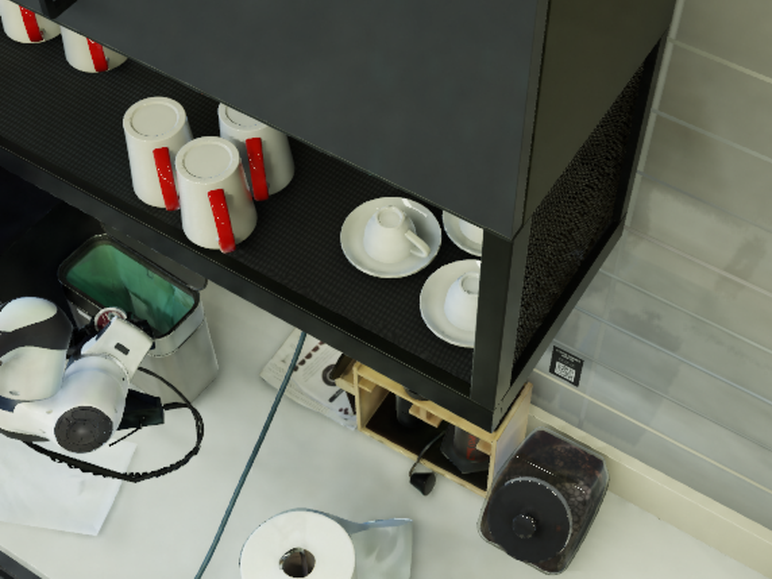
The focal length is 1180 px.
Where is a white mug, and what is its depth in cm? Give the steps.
Pixel: (213, 223)
Opposite edges: (209, 136), (223, 252)
Size in the image = sqrt((223 - 209)**2 + (252 - 136)**2) = 117 px
Real size ~ 13.5 cm
Depth = focal length * real size / size in the image = 1180 * 13.5 / 117 = 136.2 cm
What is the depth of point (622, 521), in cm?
189.7
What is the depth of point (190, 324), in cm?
188.9
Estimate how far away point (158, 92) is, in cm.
155.5
